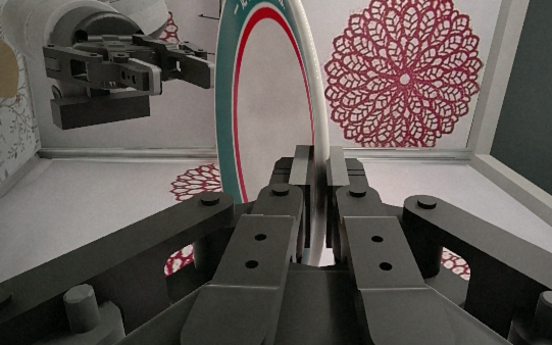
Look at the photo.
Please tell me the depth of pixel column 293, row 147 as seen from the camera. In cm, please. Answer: 19.5 centimetres
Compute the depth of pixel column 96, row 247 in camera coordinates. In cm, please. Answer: 9.4 centimetres
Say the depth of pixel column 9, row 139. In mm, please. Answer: 710 millimetres
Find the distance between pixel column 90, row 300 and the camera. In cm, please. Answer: 8.1 centimetres
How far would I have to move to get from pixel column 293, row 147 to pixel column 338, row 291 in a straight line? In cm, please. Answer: 12.1 centimetres
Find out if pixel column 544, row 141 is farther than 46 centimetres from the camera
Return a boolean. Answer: True
